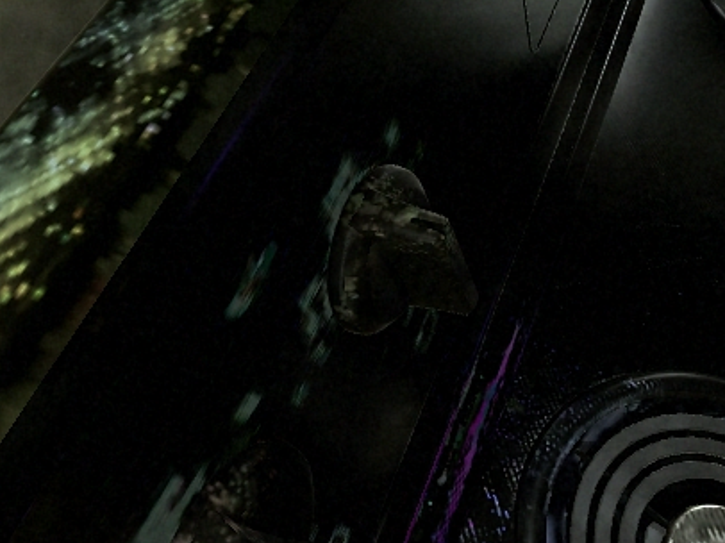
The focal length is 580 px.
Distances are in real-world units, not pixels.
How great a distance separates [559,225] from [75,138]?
343 millimetres

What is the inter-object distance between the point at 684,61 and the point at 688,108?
0.044 metres

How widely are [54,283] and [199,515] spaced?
0.053 m

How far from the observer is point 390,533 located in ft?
1.041

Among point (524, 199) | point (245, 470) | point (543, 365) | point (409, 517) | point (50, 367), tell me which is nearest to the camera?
point (50, 367)

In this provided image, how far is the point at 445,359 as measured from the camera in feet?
1.140

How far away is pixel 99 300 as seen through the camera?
8.4 centimetres

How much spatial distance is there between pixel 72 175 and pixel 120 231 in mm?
14

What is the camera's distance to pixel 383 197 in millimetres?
130

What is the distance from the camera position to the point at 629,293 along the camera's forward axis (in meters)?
0.366

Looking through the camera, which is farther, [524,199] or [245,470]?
[524,199]

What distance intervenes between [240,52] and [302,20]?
0.050ft

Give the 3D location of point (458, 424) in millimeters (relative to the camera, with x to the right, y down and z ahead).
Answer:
(55, 87, 345)

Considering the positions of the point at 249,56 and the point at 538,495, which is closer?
the point at 249,56

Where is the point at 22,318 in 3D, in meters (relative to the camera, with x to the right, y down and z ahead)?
(-0.048, 0.006, 0.081)

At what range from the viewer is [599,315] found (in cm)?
36.3

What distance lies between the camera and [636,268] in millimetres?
371

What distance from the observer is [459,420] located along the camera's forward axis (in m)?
0.346

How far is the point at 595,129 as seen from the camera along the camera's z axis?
41.2 centimetres

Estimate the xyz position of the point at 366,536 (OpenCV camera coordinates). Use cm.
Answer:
(0.1, 8.6, 19.8)

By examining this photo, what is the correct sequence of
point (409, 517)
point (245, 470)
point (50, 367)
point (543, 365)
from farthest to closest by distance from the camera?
point (543, 365)
point (409, 517)
point (245, 470)
point (50, 367)

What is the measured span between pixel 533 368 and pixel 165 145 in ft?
1.005

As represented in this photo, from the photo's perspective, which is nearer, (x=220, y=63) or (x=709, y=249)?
(x=220, y=63)
